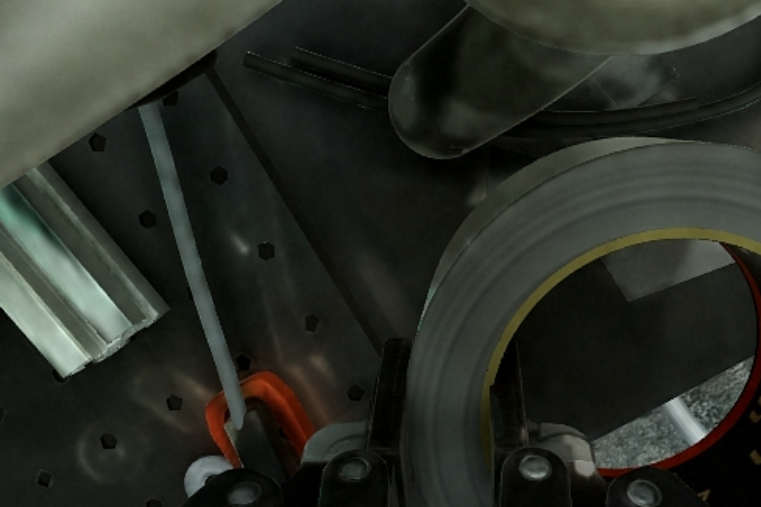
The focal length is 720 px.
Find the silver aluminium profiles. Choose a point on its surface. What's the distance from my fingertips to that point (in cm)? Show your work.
Where the fingertips would meet: at (451, 368), depth ≈ 16.9 cm
Silver aluminium profiles: at (7, 247), depth ≈ 19.6 cm
Forward = object depth - fingertip depth = 19.6 - 16.9 = 2.7 cm
Right of the fingertips ≈ -12.2 cm
Down from the fingertips ≈ -3.2 cm
Distance = √(forward² + right² + down²) = √(2.7² + (-12.2)² + (-3.2)²) = 12.9 cm
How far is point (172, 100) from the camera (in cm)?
20.8
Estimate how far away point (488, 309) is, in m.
0.144
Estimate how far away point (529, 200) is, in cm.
13.8
